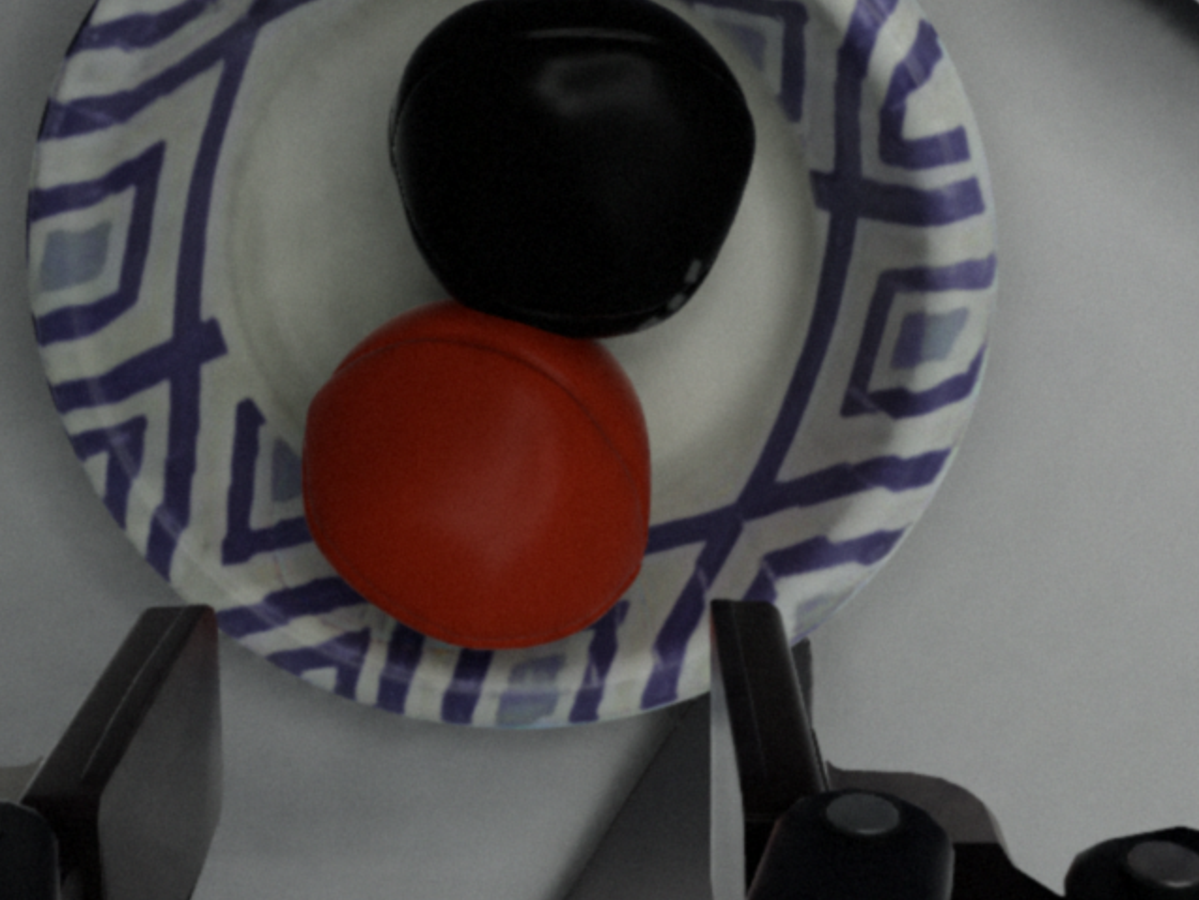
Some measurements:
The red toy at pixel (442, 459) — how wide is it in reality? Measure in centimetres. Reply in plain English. The physical width of the red toy at pixel (442, 459) comes out to 5.5 centimeters.
